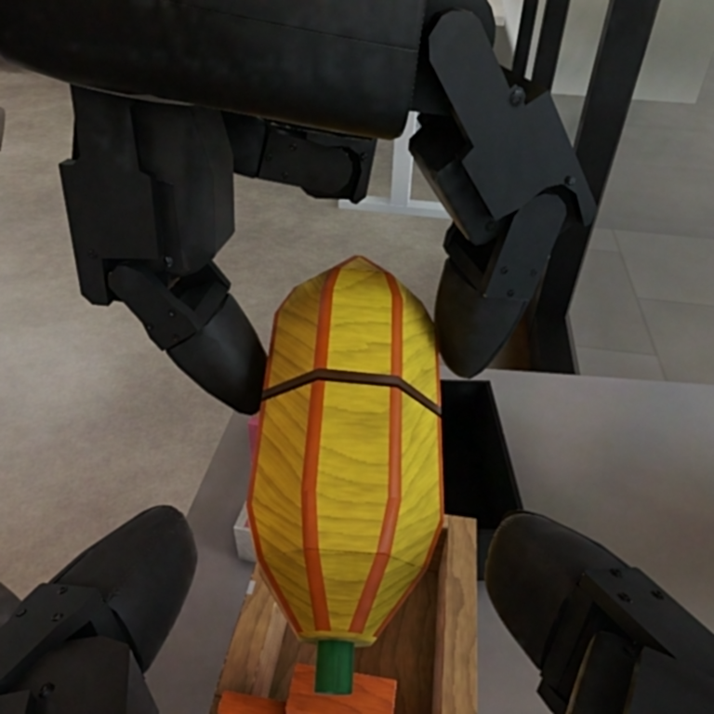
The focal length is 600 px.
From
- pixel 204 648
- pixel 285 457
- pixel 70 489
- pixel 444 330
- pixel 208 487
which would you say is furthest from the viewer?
pixel 70 489

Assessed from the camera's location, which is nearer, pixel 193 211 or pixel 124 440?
pixel 193 211

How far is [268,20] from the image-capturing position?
95 millimetres

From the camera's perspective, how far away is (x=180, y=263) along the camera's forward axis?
144 mm

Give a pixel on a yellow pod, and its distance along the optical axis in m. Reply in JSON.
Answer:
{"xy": [377, 459], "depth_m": 0.132}

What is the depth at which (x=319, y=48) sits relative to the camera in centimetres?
9.9

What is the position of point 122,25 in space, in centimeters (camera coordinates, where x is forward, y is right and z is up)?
(9.6, -3.7, 5.3)

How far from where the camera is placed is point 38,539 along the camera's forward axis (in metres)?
1.229

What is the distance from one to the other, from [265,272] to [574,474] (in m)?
1.755

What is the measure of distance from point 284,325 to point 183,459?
132.7 cm

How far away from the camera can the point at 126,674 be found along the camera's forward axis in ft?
0.302

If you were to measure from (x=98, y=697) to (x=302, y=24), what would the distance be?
10.7cm

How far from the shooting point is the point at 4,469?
137.1 centimetres

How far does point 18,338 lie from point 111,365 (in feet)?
1.070

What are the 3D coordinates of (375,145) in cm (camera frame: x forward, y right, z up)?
(17.3, 0.5, 6.1)

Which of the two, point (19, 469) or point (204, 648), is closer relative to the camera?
point (204, 648)

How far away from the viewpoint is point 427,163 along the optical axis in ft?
0.423

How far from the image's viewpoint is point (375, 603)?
128 millimetres
